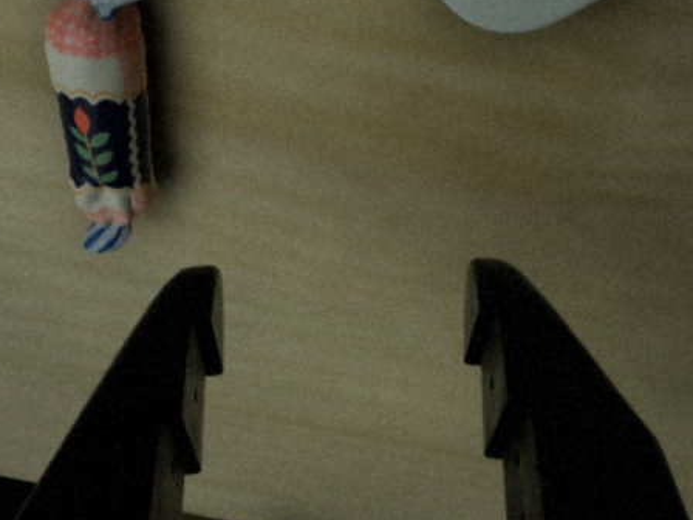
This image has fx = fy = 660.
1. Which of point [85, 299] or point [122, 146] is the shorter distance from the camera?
point [122, 146]
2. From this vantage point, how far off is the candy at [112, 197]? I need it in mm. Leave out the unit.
108
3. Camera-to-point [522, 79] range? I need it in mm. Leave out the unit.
99
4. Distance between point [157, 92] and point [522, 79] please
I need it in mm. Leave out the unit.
59
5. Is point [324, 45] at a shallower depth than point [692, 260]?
yes
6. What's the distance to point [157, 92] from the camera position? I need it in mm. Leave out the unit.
108
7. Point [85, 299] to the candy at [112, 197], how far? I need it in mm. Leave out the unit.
48
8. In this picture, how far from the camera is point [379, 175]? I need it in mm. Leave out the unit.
114
